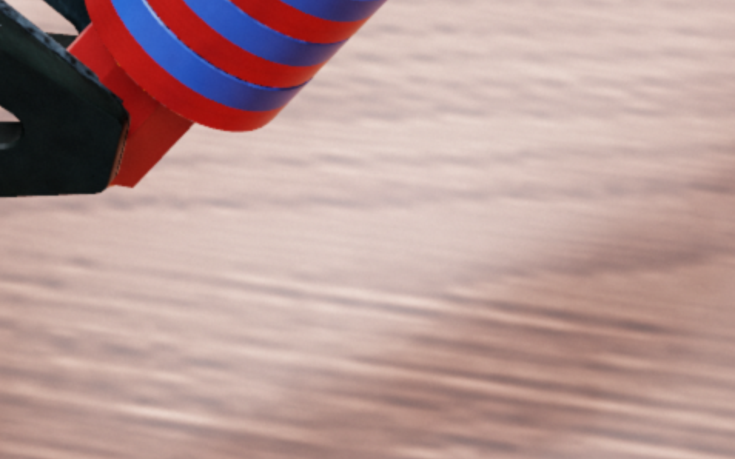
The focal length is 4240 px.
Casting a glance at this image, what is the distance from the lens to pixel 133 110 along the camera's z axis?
65.3cm

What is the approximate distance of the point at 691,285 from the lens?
2.648 ft

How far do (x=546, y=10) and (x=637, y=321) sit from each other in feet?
0.250

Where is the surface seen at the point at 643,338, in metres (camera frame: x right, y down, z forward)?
(0.052, 0.020, 0.801)

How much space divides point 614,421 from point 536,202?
0.052 meters

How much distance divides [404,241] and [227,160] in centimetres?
4.0

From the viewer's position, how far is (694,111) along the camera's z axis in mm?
830

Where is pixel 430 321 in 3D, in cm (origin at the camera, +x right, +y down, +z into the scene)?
(1.2, 1.7, 80.4)

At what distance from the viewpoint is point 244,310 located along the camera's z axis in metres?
0.807

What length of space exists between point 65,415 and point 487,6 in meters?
0.124

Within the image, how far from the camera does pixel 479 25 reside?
0.844 meters

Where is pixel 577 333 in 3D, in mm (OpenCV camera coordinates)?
(40, 20, 802)

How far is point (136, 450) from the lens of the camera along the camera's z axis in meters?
0.789

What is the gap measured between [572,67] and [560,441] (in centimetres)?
8.7

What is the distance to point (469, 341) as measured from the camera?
0.801 m

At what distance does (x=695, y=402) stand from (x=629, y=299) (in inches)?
1.02

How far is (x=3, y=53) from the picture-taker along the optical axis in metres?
0.645

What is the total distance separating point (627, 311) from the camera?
31.65 inches
